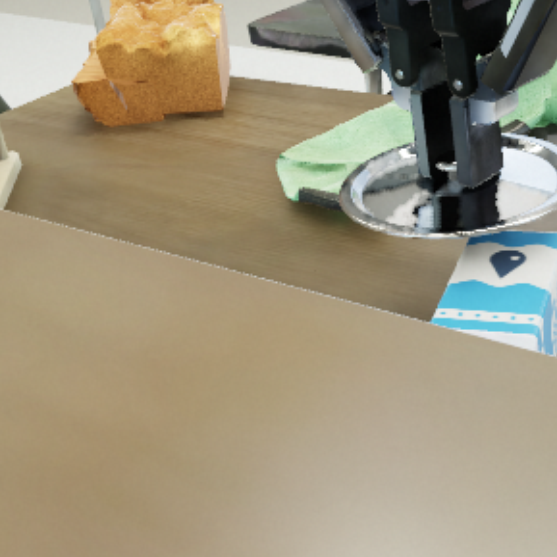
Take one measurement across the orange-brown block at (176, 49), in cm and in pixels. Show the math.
Real size ~ 10.2 cm
Edges: (86, 59), (229, 44)
Size in the image = sqrt((229 - 86)**2 + (59 - 44)**2) = 144 px
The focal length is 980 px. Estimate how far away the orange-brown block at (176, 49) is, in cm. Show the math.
Depth = focal length * real size / size in the image = 980 * 10.2 / 144 = 69.4 cm
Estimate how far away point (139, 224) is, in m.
0.536
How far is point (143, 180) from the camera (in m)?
0.590
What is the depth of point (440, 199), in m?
0.387
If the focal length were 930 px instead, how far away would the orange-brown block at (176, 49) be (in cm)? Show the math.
Depth = focal length * real size / size in the image = 930 * 10.2 / 144 = 65.9 cm
